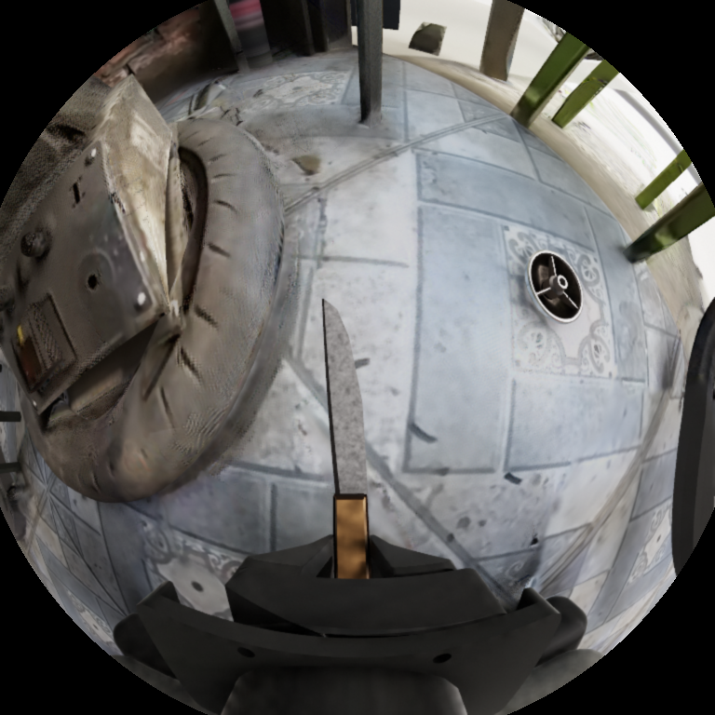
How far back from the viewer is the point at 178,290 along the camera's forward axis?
5.47 inches

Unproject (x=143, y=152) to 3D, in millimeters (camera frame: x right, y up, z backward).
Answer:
(-158, 152, -109)

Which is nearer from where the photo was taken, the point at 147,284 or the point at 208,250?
the point at 147,284

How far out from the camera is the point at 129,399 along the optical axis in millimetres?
129

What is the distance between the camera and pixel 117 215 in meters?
0.09

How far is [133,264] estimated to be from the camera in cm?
10.6

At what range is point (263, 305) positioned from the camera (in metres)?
0.17

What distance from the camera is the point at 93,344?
0.12 meters

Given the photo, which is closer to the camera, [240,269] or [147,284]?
[147,284]

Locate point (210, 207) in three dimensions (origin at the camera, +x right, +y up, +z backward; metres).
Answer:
(-0.102, 0.105, -0.147)

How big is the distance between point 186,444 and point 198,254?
12.3 centimetres

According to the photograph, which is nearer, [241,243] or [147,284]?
[147,284]

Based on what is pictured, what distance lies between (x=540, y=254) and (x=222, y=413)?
11.95 inches

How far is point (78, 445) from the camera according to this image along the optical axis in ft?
0.41

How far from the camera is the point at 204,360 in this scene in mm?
140

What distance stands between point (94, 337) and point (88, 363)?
23 millimetres

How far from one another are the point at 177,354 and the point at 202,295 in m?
0.04
